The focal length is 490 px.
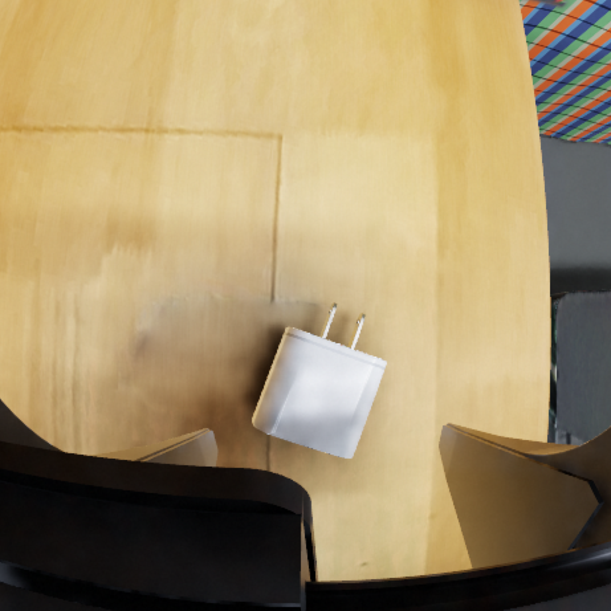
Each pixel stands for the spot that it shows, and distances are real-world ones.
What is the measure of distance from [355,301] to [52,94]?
17.7 centimetres

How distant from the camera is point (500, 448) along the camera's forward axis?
10.2 cm

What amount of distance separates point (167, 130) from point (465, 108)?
152 millimetres

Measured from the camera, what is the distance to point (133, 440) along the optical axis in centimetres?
20.3

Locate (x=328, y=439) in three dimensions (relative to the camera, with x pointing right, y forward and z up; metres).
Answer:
(0.008, 0.189, -0.053)

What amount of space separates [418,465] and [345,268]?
0.325 ft

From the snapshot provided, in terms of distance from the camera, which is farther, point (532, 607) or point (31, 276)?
point (31, 276)

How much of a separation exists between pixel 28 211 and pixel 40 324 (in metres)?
0.051

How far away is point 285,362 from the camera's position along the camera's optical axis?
0.190 metres

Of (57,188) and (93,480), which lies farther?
(57,188)

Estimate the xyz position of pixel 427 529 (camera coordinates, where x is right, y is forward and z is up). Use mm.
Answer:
(57, 221, -111)

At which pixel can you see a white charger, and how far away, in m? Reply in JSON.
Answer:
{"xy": [296, 403], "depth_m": 0.188}

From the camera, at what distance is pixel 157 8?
0.695ft

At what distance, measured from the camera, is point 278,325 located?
0.706 feet

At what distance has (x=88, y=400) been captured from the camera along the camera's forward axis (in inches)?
7.92

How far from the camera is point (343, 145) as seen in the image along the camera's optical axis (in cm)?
22.3

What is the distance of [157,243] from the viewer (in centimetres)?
20.9

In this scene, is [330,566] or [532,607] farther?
[330,566]
